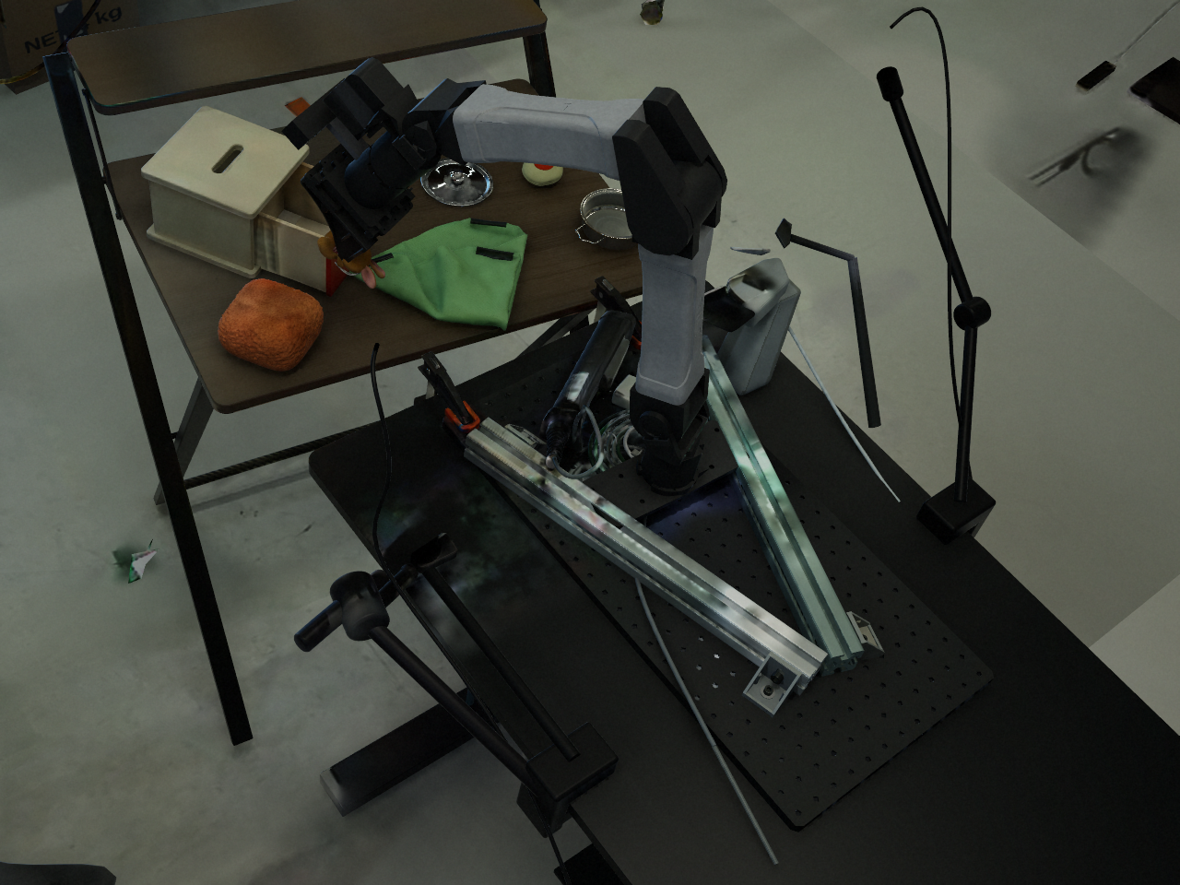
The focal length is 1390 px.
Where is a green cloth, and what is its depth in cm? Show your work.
Position in the image: (458, 286)
Edge pixels: (373, 256), (518, 278)
Apparent span = sqrt((518 - 373)^2 + (278 - 256)^2) = 147 px
Actual span ≈ 18.8 cm
Depth = focal length * actual span / apparent span = 1390 * 18.8 / 147 = 177.8 cm
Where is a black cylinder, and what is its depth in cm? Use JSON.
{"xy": [612, 334], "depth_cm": 166.8}
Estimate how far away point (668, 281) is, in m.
1.338
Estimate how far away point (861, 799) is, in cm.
140.0
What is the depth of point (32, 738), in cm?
206.2
